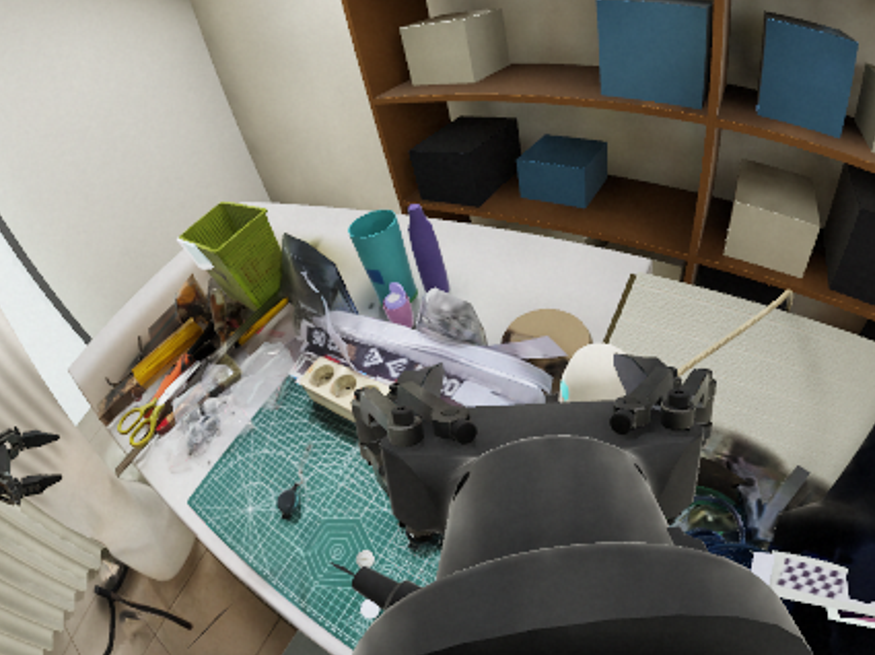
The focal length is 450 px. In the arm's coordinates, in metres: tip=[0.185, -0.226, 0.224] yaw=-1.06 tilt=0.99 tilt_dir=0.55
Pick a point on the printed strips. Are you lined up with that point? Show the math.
Printed strips: pixel (388, 373)
Spot straight below the gripper: (547, 531)
Gap right in the picture ≈ -0.195 m
Gap up in the picture ≈ 0.224 m
Picture right, in the arm's axes = (cos(yaw), sin(yaw)) = (cos(-1.06), sin(-1.06)) = (0.489, -0.872)
Picture up, in the arm's axes = (-sin(yaw), cos(yaw)) = (0.872, 0.489)
Move = gap right · picture right + gap up · picture up = -0.195 · (0.489, -0.872) + 0.224 · (0.872, 0.489) = (0.100, 0.280) m
Target = tip + move = (0.185, -0.226) + (0.100, 0.280) = (0.285, 0.054) m
Length of the move = √(0.100² + 0.280²) = 0.297 m
Lined up (within 0.02 m)? 0.297 ≥ 0.02, so no
